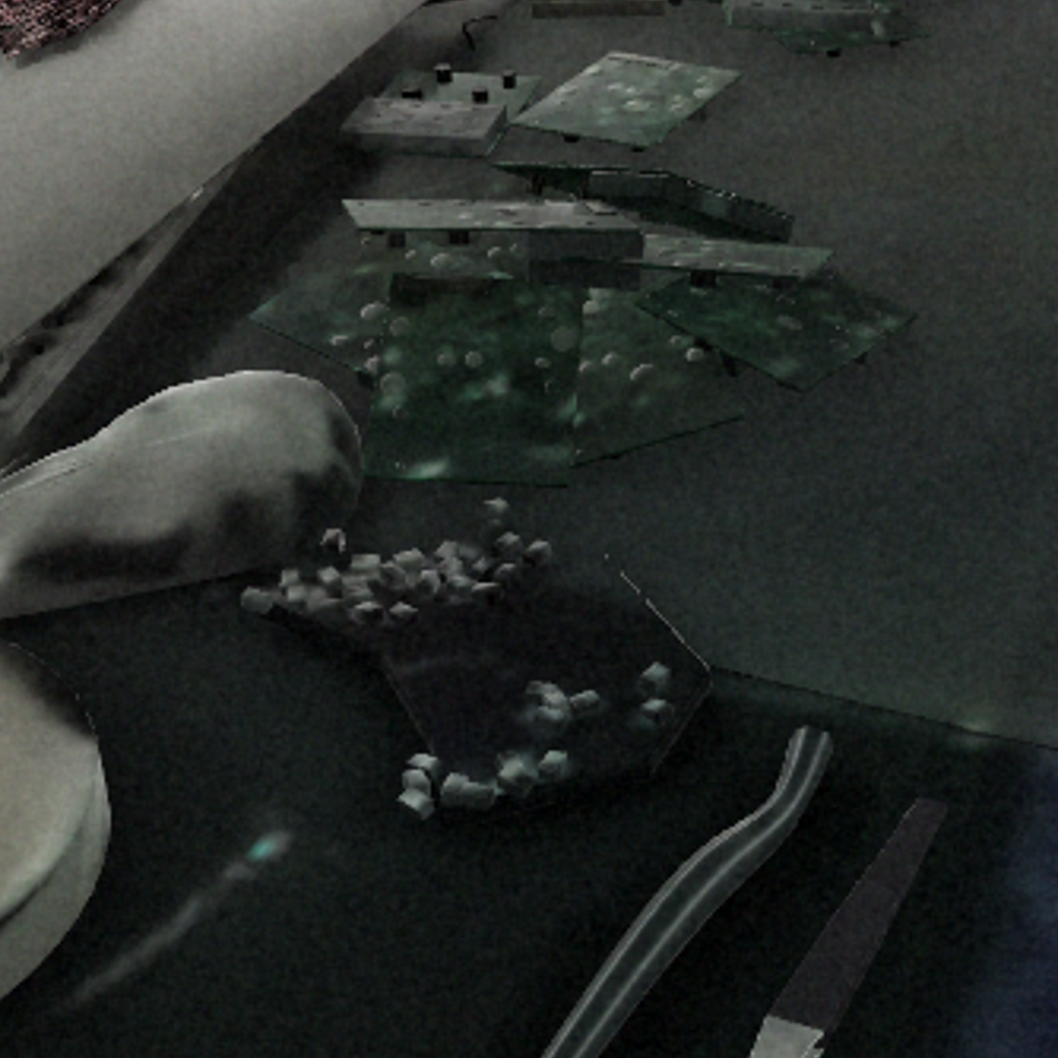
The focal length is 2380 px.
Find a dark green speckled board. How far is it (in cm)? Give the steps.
Location: (473, 375)
Edges: (377, 373), (576, 389)
Size in the image = √((576 − 377)² + (389 − 373)²) = 200 px
Actual size ≈ 5.6 cm
Distance = focal length × actual size ÷ size in the image = 2380 × 5.6 ÷ 200 = 66.6 cm
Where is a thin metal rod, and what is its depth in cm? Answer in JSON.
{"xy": [673, 923], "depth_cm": 48.7}
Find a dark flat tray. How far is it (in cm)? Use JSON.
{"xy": [549, 647], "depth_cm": 57.6}
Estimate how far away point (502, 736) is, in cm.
54.7
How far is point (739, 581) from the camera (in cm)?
61.1
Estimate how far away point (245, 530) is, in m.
0.617
